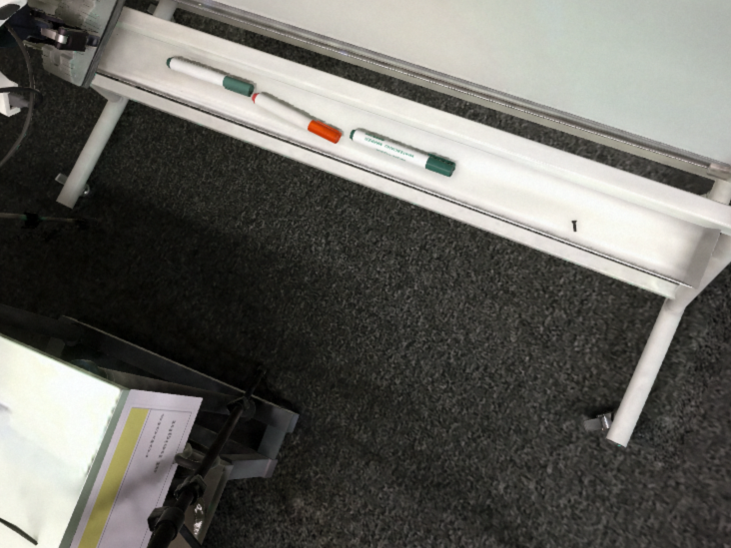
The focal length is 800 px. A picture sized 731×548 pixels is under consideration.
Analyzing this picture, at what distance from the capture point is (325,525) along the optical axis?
5.302ft

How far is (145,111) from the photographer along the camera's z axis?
190.7cm

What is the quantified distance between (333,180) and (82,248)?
62.0cm

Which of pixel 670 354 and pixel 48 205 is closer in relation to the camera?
pixel 670 354

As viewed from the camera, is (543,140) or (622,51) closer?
(622,51)

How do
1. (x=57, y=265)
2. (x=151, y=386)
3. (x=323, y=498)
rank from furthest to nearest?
(x=57, y=265) > (x=323, y=498) > (x=151, y=386)

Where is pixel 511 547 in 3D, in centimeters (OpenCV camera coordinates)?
(27.9, 52.1, 152.8)

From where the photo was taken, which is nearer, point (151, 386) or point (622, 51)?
point (622, 51)

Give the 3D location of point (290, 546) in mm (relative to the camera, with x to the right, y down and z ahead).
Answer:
(-153, 553, 1624)

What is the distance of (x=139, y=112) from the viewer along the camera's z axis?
6.269 ft

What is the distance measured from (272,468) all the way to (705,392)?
0.856 m

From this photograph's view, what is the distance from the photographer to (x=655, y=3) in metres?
0.536

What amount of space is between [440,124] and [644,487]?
0.879m

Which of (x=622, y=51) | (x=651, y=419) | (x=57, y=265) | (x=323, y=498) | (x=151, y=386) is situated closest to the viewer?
(x=622, y=51)

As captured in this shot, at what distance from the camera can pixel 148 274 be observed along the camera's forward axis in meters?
1.819

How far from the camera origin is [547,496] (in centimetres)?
153.2

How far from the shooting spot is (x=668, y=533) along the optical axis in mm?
1472

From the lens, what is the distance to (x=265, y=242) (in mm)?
1770

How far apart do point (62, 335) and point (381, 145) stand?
0.959m

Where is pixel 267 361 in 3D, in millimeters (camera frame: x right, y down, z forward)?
(-211, 188, 1713)

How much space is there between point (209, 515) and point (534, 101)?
3.197ft

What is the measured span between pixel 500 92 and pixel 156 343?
121.9 centimetres

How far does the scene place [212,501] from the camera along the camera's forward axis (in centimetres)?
139.4
